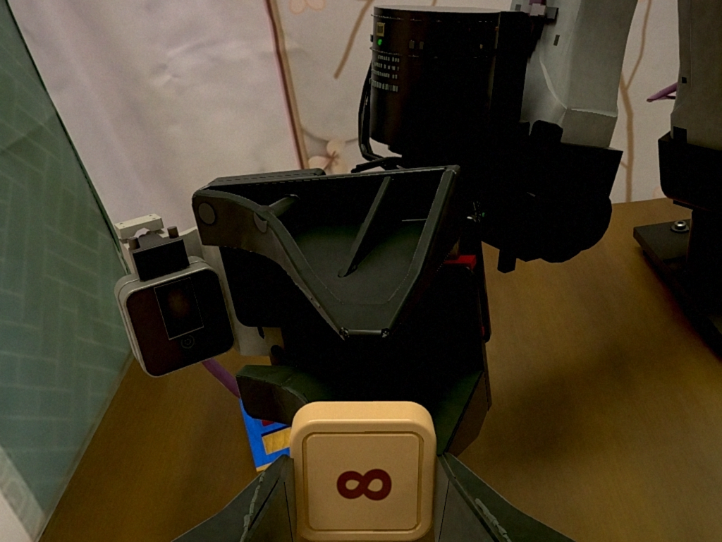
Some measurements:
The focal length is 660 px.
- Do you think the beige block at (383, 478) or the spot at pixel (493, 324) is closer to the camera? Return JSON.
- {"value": "beige block at (383, 478)"}
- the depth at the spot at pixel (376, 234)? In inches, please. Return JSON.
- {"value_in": 8.0}
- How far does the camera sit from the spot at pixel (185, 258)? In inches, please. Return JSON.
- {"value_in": 11.1}
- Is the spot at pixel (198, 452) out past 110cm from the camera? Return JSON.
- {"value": false}
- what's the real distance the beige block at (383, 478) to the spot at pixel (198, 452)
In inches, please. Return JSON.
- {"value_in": 16.1}
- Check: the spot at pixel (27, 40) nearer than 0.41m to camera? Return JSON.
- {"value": false}
